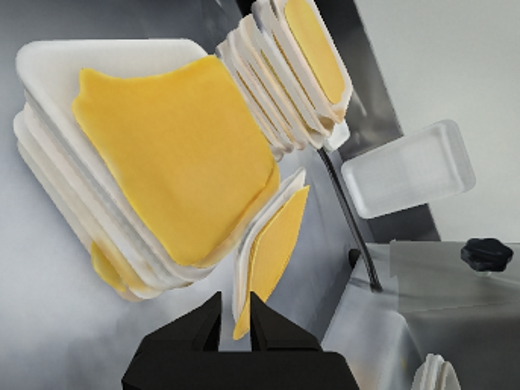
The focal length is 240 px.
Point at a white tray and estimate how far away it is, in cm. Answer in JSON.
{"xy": [432, 149], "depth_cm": 46.1}
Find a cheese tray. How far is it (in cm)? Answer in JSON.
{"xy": [281, 245], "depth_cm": 26.8}
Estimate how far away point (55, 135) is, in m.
0.11
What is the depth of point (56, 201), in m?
0.14
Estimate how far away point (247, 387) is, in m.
0.07
